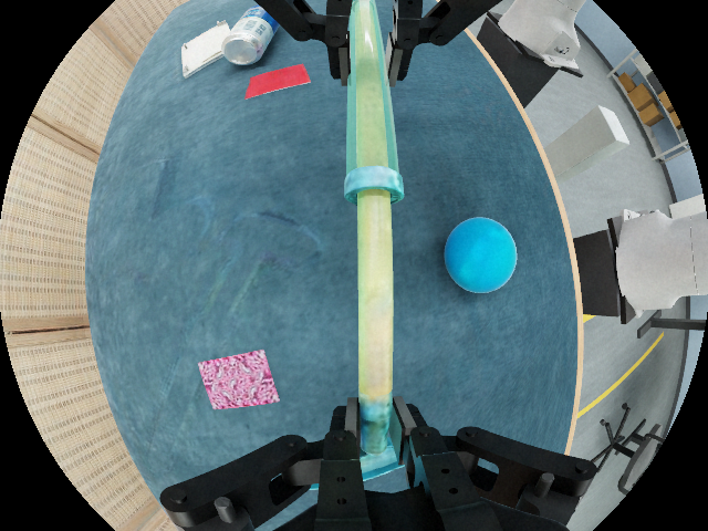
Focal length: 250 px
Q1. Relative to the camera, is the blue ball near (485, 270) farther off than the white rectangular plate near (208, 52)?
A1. no

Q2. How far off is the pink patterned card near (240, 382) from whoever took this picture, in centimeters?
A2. 21.4 cm

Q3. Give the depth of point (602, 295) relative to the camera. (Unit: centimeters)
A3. 25.5 cm

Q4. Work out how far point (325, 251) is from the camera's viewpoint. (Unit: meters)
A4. 0.228 m

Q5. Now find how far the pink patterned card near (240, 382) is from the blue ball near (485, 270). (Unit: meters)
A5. 0.248 m

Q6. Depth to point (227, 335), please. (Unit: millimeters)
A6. 220 mm

